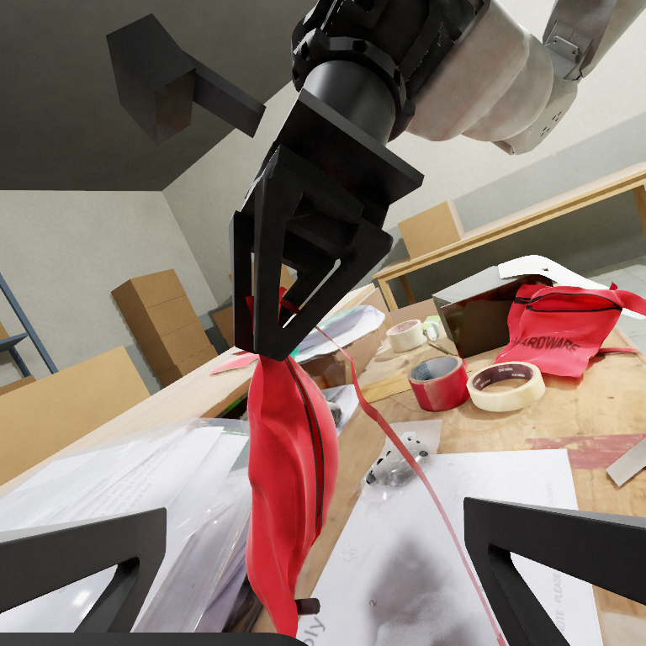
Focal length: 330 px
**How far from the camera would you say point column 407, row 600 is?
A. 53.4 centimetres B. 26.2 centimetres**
B

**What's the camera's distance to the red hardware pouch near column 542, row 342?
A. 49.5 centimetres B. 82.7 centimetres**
A

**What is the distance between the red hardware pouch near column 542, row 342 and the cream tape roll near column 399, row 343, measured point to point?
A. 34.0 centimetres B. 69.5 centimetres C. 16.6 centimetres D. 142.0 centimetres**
A

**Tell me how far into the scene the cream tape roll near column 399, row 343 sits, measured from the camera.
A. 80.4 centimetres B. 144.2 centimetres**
A

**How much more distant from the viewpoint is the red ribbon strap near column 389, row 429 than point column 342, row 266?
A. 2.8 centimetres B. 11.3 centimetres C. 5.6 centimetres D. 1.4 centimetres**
A

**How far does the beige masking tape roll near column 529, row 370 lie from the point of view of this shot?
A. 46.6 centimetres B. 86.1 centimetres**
A

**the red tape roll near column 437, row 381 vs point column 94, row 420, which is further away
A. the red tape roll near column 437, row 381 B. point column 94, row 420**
B

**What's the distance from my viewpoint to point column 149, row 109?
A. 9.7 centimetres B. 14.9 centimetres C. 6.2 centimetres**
B

